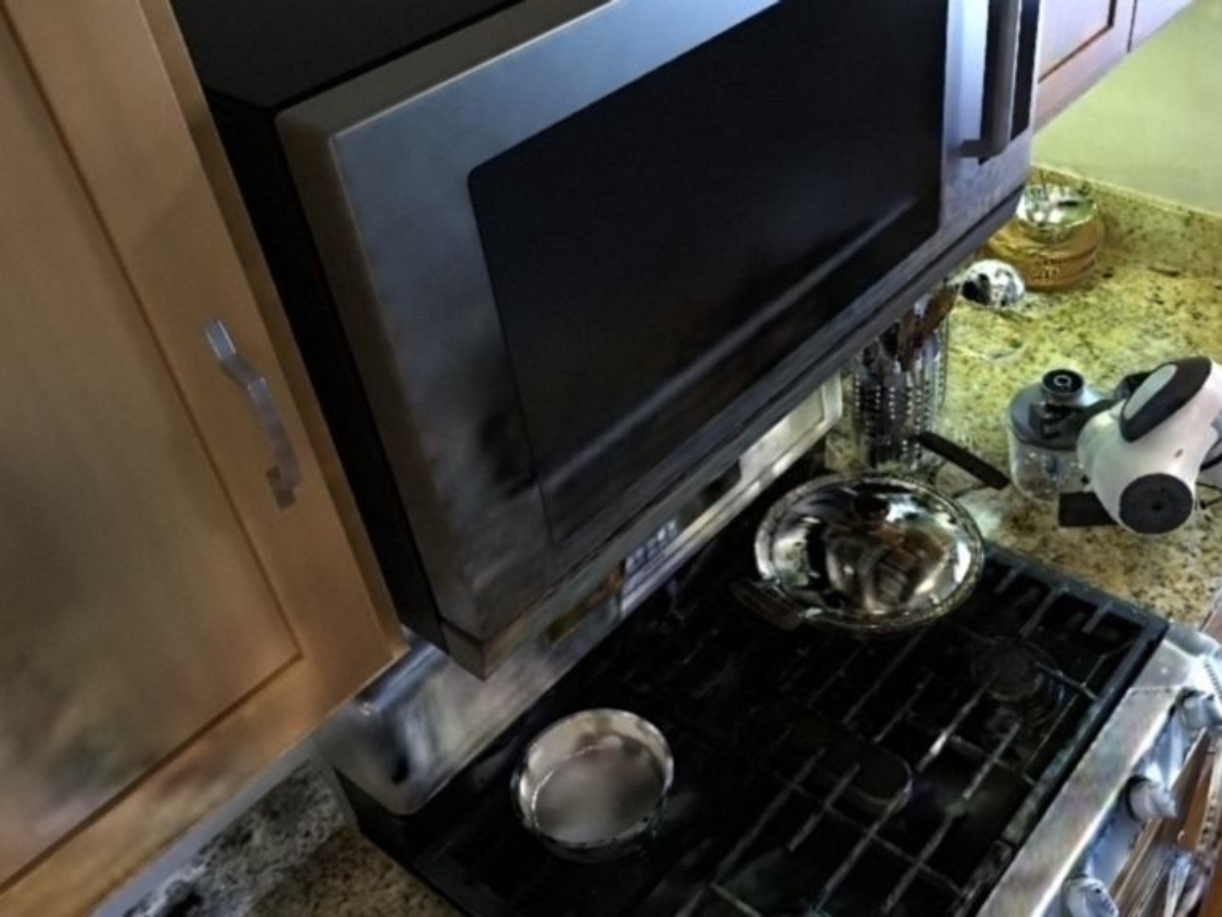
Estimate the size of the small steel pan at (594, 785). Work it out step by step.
Actual size: about 16.8 cm
Opposite edges: (539, 839), (652, 726)
Size in the image = sqrt((652 - 539)^2 + (839 - 726)^2) = 160 px
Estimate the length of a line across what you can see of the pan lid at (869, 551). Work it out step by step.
Actual size: about 27.3 cm
Opposite edges: (754, 551), (981, 551)
Size in the image = 981 - 754 = 227 px
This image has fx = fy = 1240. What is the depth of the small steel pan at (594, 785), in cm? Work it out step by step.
Depth = focal length * actual size / size in the image = 1240 * 16.8 / 160 = 130.2 cm
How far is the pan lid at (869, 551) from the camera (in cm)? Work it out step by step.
Depth = focal length * actual size / size in the image = 1240 * 27.3 / 227 = 149.1 cm
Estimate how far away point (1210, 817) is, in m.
1.388
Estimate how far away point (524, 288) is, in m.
0.726
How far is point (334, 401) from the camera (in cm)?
75.2
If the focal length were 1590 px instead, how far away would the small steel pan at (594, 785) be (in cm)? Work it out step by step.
Depth = focal length * actual size / size in the image = 1590 * 16.8 / 160 = 166.9 cm
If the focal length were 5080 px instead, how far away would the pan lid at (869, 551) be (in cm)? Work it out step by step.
Depth = focal length * actual size / size in the image = 5080 * 27.3 / 227 = 610.9 cm
